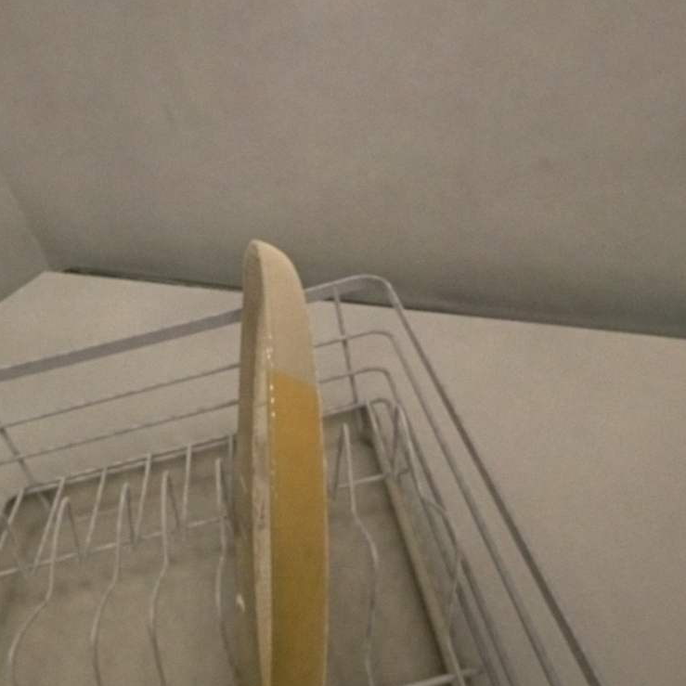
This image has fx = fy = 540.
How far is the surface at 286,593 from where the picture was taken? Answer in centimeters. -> approx. 14.2 centimeters
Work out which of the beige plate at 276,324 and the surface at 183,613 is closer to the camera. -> the beige plate at 276,324
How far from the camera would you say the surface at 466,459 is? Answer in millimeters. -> approx. 413 millimeters
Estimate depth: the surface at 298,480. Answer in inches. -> approx. 5.8 inches
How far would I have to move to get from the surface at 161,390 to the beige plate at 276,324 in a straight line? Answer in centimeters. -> approx. 40.1 centimeters
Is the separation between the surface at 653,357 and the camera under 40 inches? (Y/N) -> Y
